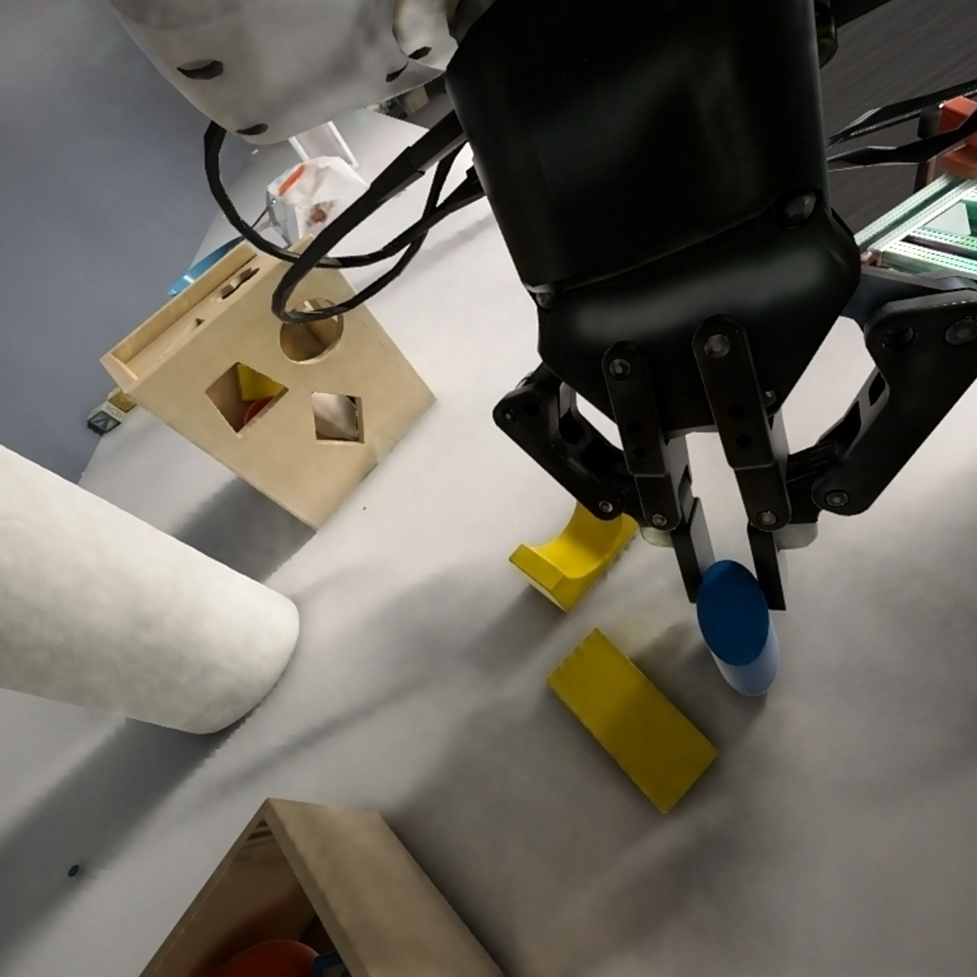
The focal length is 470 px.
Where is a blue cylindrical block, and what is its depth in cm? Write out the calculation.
Location: (742, 627)
Endpoints: (717, 561), (756, 695)
Size in the image = sqrt((756 - 717)^2 + (695 - 561)^2) = 140 px
Physical size: about 4.8 cm
Depth = focal length * physical size / size in the image = 470 * 4.8 / 140 = 16.1 cm
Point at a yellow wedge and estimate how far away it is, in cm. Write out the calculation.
Location: (593, 669)
Endpoints: (603, 746), (660, 692)
Size in the image = sqrt((660 - 603)^2 + (746 - 692)^2) = 79 px
Physical size: about 2.9 cm
Depth = focal length * physical size / size in the image = 470 * 2.9 / 79 = 17.3 cm
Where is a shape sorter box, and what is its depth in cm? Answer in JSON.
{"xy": [167, 375], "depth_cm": 25.8}
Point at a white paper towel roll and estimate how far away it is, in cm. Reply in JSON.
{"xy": [73, 565], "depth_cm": 19.8}
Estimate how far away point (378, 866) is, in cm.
16.7
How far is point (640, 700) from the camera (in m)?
0.175
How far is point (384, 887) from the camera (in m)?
0.158
